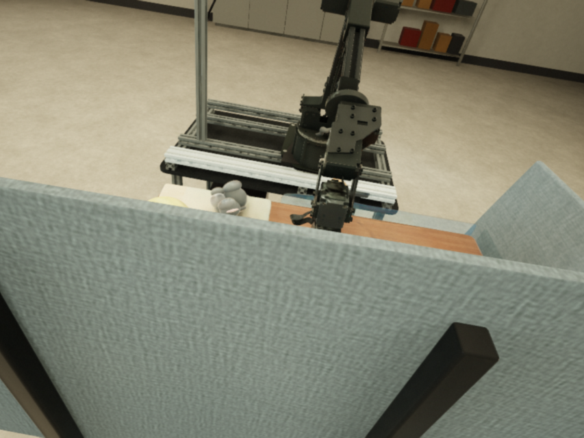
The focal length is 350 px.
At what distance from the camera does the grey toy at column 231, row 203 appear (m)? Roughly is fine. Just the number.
0.43
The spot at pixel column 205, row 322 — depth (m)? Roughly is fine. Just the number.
0.23
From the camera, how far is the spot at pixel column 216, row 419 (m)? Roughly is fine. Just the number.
0.33
